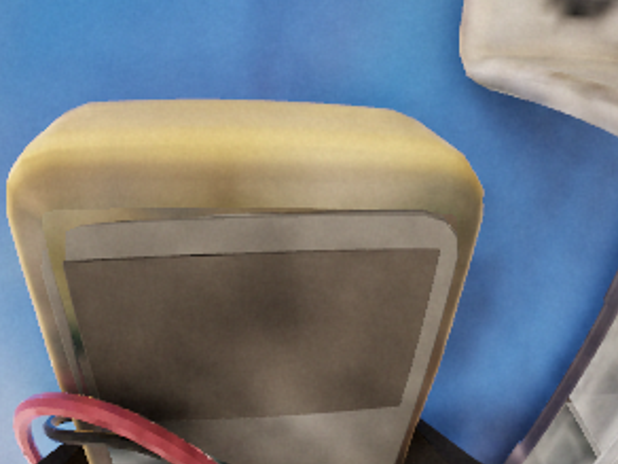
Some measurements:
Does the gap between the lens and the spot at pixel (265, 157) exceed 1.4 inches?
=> Yes.
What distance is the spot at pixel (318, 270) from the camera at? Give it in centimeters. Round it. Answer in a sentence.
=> The camera is separated from the spot at pixel (318, 270) by 7 centimeters.
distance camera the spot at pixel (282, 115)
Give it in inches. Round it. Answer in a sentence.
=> From the lens, the spot at pixel (282, 115) is about 3 inches away.
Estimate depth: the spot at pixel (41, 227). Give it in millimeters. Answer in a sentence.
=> Along the camera's viewing axis, the spot at pixel (41, 227) is 62 millimeters out.
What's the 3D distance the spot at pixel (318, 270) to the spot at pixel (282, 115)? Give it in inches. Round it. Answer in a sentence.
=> Taking depth into account, the spot at pixel (318, 270) and the spot at pixel (282, 115) are 1 inch apart.
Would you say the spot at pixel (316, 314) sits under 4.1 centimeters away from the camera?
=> No.
